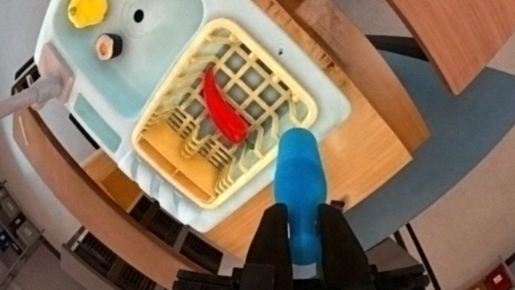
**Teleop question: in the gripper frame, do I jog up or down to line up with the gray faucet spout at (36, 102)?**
Shift up.

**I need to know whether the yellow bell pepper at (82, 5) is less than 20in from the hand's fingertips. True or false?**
true

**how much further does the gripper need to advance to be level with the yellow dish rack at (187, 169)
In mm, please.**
About 127mm, forward only.

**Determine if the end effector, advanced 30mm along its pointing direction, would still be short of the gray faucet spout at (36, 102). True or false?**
true

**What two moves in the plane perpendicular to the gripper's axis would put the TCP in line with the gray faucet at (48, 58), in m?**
Move 0.328m left and 0.102m up.

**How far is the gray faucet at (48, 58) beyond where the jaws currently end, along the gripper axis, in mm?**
Approx. 121mm.

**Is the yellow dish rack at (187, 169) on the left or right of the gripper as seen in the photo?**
The yellow dish rack at (187, 169)? left.

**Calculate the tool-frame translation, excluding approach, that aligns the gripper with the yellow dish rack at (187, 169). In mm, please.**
Move 121mm left and 51mm down.

